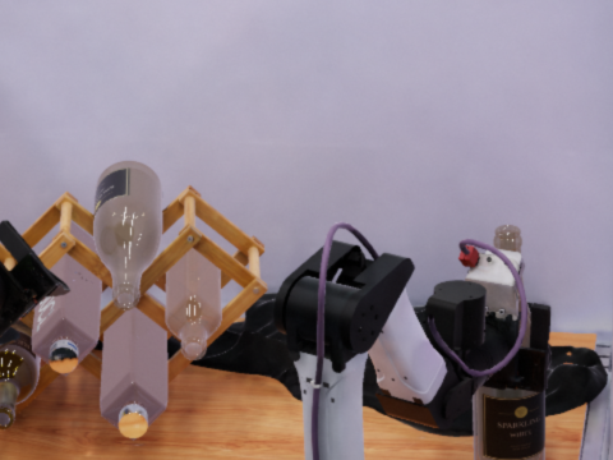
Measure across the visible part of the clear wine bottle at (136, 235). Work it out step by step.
Actual size ≈ 8.2 cm
Edge pixels: (93, 235), (162, 235)
Apparent size = 162 - 93 = 69 px
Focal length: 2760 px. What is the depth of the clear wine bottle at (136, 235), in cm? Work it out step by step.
Distance = focal length * actual size / apparent size = 2760 * 8.2 / 69 = 328.0 cm
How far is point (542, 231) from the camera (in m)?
3.515
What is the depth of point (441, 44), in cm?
343.6
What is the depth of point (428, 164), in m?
3.505
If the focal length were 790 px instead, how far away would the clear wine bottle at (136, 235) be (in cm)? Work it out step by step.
Distance = focal length * actual size / apparent size = 790 * 8.2 / 69 = 93.9 cm
